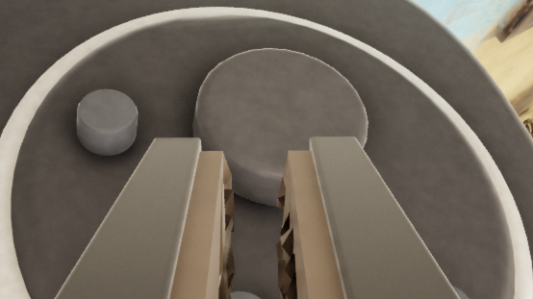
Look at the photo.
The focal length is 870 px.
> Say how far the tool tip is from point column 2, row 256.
2.8 in.
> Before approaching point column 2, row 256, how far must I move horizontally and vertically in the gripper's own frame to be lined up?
1.6 in to the left and 0.8 in down.
